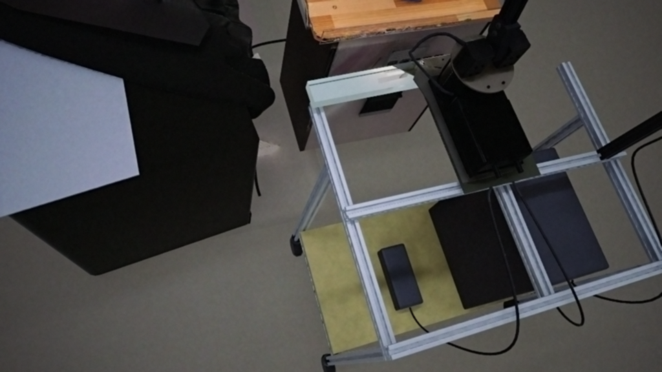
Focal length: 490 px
Guess how far the large black bin near (116, 185) is from the lens. 761mm
Along the viewing direction, how far away is point (191, 33)? 801mm
Looking at this photo, what's the depth of point (612, 163)? 897mm
Can you measure the large black bin near (116, 185) to point (447, 190)? 524mm
Say the depth of point (144, 102). 817mm
